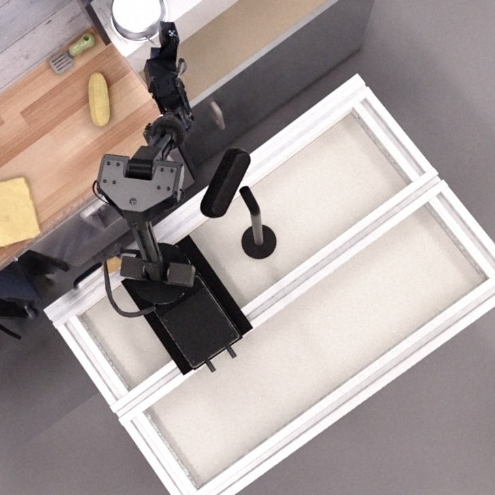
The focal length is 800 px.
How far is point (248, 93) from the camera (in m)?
1.62
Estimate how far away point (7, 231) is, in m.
1.39
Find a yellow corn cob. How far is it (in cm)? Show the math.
Location: (98, 88)
Edge pixels: (97, 72), (100, 125)
Span in pixels = sqrt((100 - 97)^2 + (125 - 72)^2) = 53 px
True span: about 9.1 cm
Depth = focal length * true span / span in pixels = 800 * 9.1 / 53 = 137.4 cm
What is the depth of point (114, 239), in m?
1.86
